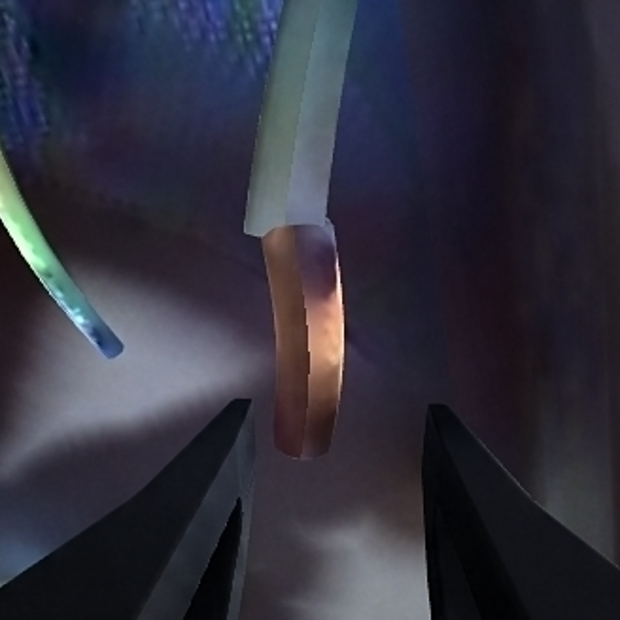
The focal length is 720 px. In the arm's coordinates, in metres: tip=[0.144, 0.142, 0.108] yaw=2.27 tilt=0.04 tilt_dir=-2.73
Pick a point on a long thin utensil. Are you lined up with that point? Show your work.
Long thin utensil: pixel (282, 169)
Going straight down, the gripper lands at: (340, 342)
Gap right in the image: about -0.010 m
Gap up in the image: about 0.036 m
Image right, in the arm's axes = (cos(yaw), sin(yaw)) = (cos(2.27), sin(2.27)) = (-0.644, 0.765)
Image up, in the arm's axes = (-sin(yaw), cos(yaw)) = (-0.765, -0.644)
Move = gap right * image right + gap up * image up = -0.010 * (-0.644, 0.765) + 0.036 * (-0.765, -0.644) = (-0.021, -0.031) m
Goal = tip + move = (0.144, 0.142) + (-0.021, -0.031) = (0.123, 0.111) m
Length of the move = sqrt((-0.021)^2 + (-0.031)^2) = 0.037 m
Lined up (within 0.02 m)? 0.037 >= 0.02, so no
